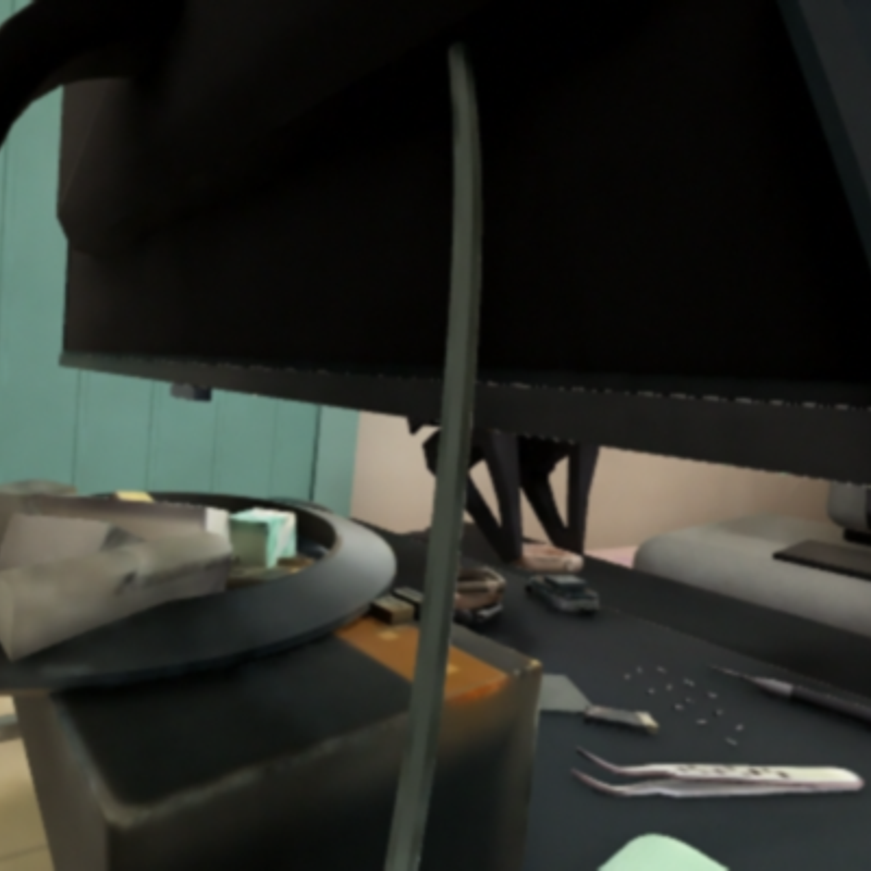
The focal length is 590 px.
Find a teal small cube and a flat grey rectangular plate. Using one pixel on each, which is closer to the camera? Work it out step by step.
Teal small cube: pixel (258, 530), depth ≈ 23.9 cm
Flat grey rectangular plate: pixel (560, 695), depth ≈ 28.4 cm
Depths: 23.9 < 28.4
Closer: teal small cube
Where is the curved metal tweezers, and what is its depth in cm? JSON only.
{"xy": [756, 784], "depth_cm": 22.8}
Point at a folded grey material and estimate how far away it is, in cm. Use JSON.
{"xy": [38, 593], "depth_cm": 14.0}
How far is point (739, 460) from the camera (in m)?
0.08
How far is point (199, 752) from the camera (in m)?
0.12
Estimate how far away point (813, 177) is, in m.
0.08
